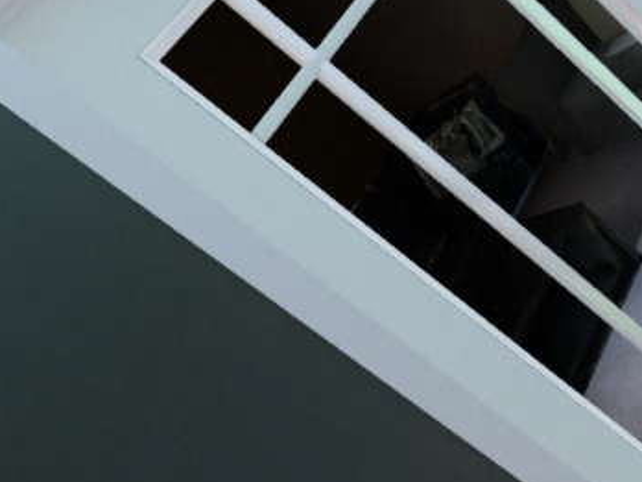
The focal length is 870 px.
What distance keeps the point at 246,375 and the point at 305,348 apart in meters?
0.074

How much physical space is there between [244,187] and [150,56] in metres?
0.198

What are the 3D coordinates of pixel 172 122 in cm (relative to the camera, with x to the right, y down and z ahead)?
(-17.8, -14.6, 109.7)

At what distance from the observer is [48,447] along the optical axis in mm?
901

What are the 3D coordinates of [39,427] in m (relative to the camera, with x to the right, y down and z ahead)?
(-0.264, 0.176, 0.901)

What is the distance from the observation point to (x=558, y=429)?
123.4 centimetres

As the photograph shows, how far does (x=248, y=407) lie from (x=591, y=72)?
0.831 m

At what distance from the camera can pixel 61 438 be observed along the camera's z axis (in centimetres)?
90.7

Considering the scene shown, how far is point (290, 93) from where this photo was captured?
3.845ft

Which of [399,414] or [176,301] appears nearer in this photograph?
[176,301]

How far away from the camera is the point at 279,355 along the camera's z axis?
1002mm

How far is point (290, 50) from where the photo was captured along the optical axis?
3.930 feet

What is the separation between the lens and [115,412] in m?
0.928

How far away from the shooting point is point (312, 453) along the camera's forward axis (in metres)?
0.997

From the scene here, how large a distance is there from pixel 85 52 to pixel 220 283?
327mm

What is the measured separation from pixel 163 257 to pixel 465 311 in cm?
44.7

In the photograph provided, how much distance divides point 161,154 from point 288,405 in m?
0.339

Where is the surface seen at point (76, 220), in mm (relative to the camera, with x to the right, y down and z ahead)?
(-246, -23, 946)

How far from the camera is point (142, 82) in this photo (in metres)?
1.092
